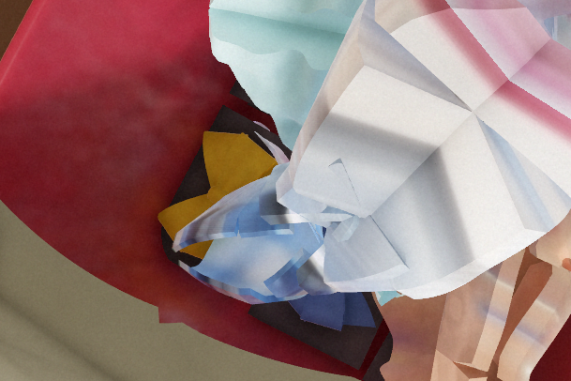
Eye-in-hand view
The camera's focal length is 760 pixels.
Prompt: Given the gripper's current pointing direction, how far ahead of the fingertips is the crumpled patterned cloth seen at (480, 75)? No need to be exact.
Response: around 0.14 m

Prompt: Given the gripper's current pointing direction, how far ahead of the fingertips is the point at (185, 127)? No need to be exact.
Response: around 0.25 m

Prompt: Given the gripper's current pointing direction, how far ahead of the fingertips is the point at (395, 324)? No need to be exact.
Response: around 0.16 m

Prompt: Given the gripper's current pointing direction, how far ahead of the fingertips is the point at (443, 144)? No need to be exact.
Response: around 0.14 m

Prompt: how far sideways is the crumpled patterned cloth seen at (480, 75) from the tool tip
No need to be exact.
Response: right: 0.05 m

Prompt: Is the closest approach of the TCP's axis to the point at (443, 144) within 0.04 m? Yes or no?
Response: no

